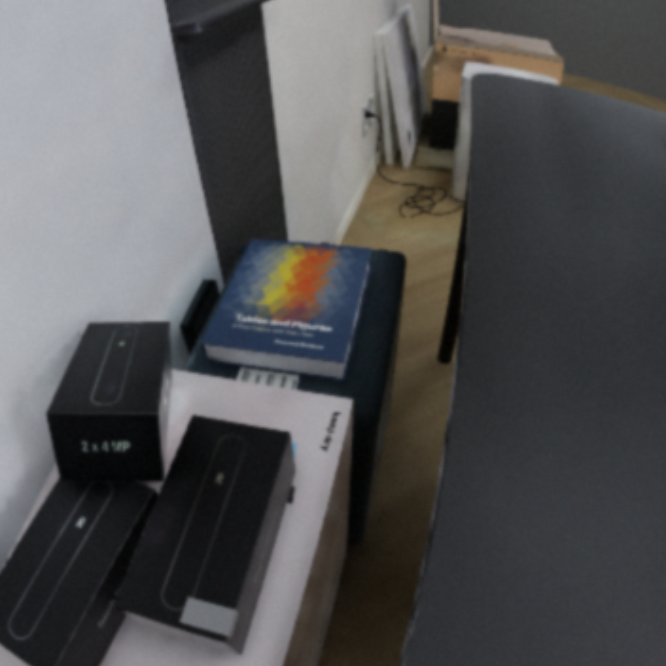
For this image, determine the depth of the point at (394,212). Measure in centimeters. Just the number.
182.5
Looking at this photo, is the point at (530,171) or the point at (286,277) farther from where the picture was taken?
point at (286,277)
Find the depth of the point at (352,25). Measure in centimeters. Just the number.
140.7
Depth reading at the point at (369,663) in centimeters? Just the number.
81.2
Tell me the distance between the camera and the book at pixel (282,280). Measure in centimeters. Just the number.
76.3
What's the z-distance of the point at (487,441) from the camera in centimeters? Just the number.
30.2
